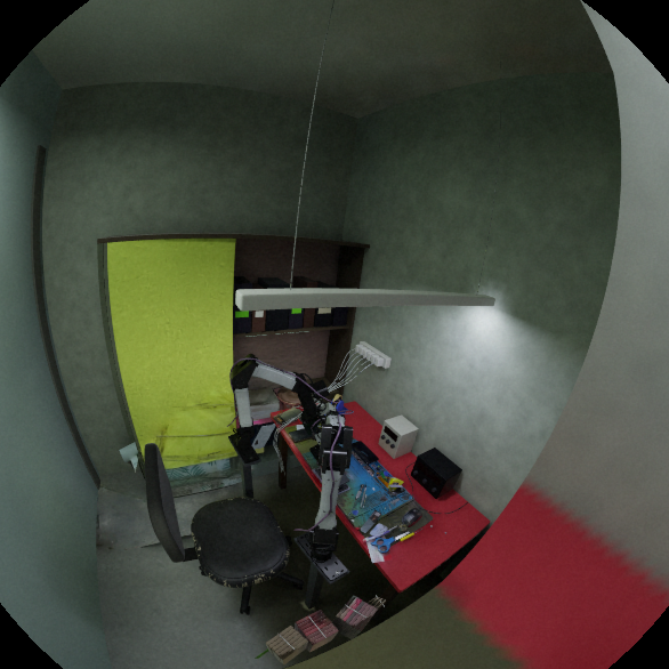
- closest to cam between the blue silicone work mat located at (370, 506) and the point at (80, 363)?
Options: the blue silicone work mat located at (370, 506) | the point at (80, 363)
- the blue silicone work mat located at (370, 506)
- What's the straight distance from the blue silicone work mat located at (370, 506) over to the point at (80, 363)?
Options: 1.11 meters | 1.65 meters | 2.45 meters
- 1.65 meters
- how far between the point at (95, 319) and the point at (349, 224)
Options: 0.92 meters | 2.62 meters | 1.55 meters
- 1.55 meters
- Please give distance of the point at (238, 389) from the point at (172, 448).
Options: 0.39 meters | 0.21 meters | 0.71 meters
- 0.71 meters
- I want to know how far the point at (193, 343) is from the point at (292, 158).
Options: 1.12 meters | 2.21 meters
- 1.12 meters
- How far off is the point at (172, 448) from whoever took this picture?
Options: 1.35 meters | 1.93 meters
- 1.35 meters
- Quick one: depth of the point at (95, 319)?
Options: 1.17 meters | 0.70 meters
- 1.17 meters
